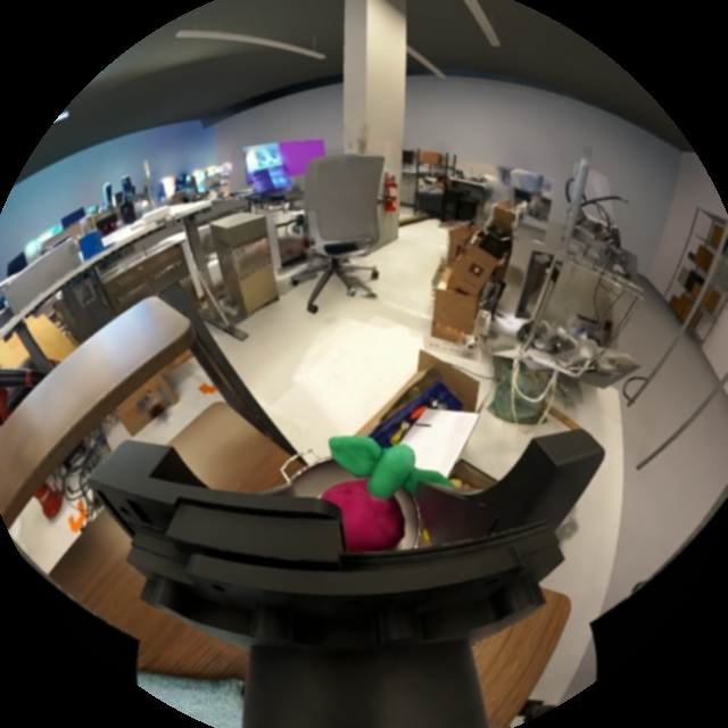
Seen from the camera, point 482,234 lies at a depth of 1.402 metres.
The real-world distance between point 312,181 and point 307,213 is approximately 0.212 metres.
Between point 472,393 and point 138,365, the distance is 1.036 metres.
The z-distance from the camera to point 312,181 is 1.340 metres.
